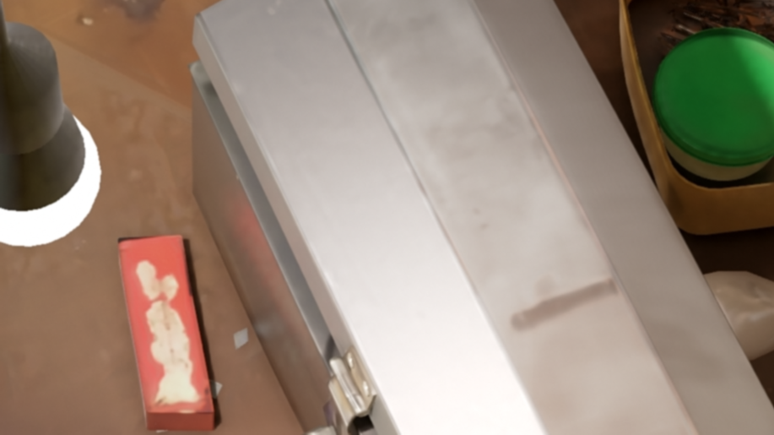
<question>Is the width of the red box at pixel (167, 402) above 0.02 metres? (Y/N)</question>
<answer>Y</answer>
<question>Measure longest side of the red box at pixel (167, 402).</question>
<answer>0.12 metres</answer>
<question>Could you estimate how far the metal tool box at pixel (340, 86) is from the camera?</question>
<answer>1.63 metres</answer>
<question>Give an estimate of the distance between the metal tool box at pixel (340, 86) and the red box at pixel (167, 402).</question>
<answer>0.28 metres</answer>
